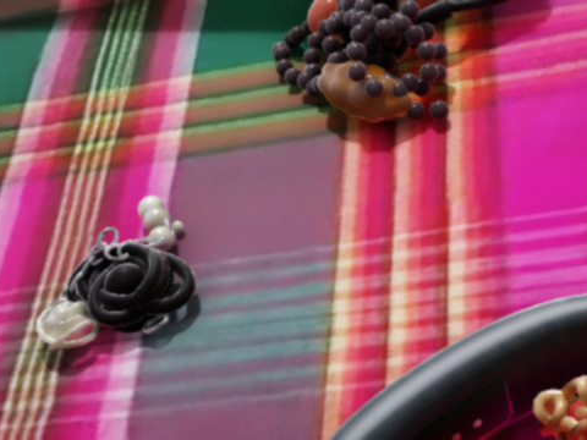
Find the distance between the dark beaded accessory at x=382, y=37 and the camera. Measure in m. Tell me briefly. -> 0.314 m from the camera.
closest to cam between pixel x=78, y=297 and pixel x=440, y=416? Tell me briefly. -> Pixel x=440, y=416, it seems.
Depth reading at pixel x=577, y=359? Measure in m. Answer in a sentence. -> I'd estimate 0.241 m.
What's the distance from my viewpoint to pixel x=110, y=304? Measure in m. Tell me briefly. -> Maybe 0.289 m.
How far back from the lens is pixel x=160, y=313? Measure in m. Answer in a sentence. -> The depth is 0.287 m.
